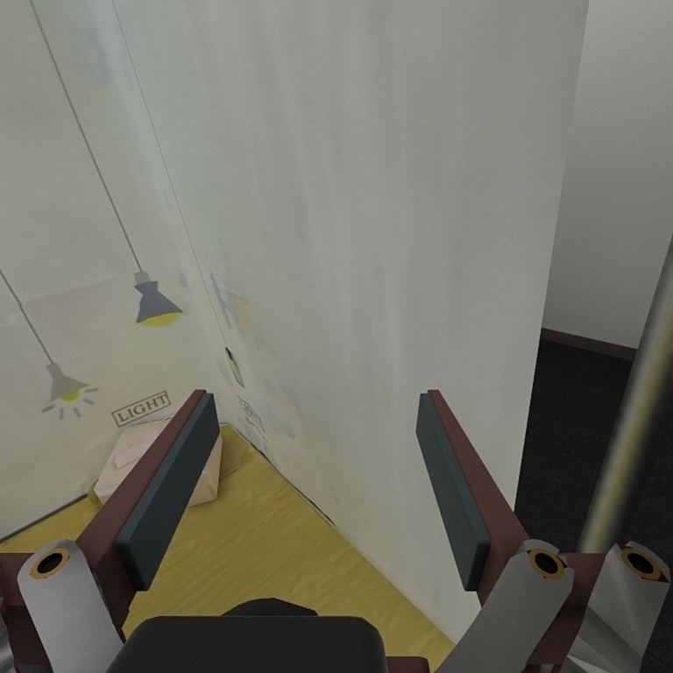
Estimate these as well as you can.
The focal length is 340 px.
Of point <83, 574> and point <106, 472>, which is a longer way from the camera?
point <106, 472>
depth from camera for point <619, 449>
around 0.212 metres
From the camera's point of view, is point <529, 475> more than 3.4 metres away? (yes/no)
no
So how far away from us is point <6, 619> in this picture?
around 0.062 metres
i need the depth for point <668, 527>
around 1.178 metres
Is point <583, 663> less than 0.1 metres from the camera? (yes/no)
yes
